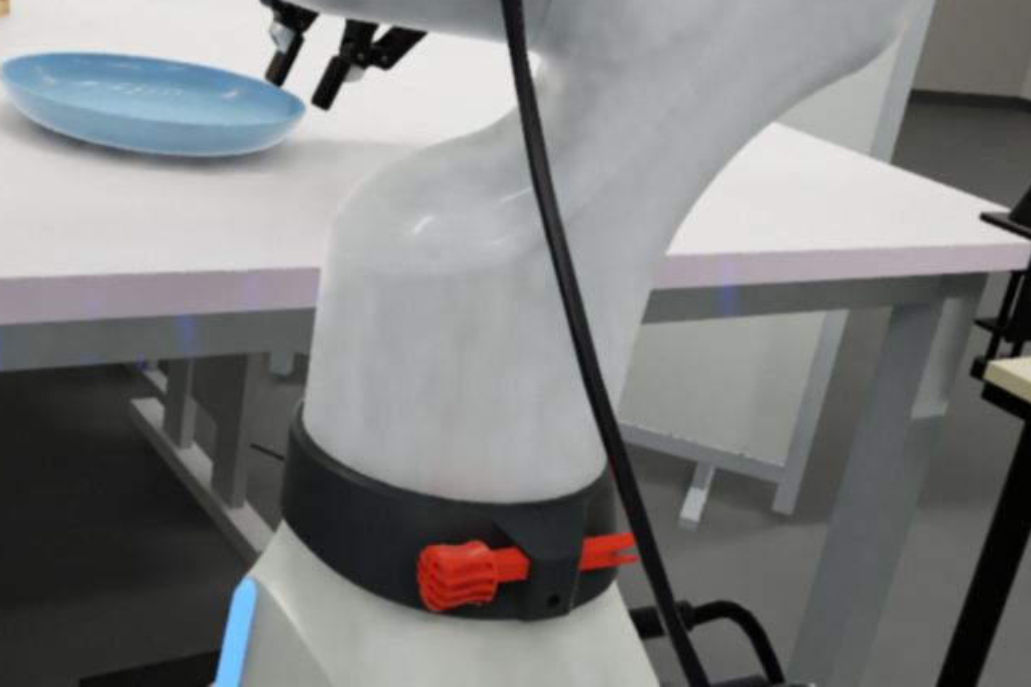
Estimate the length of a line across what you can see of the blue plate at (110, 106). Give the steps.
Actual size ≈ 18.3 cm
Opposite edges: (1, 85), (298, 123)
Apparent size = √((298 − 1)² + (123 − 85)²) = 299 px
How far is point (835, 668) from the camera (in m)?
1.240
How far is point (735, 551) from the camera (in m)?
2.132
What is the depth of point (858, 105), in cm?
202.4
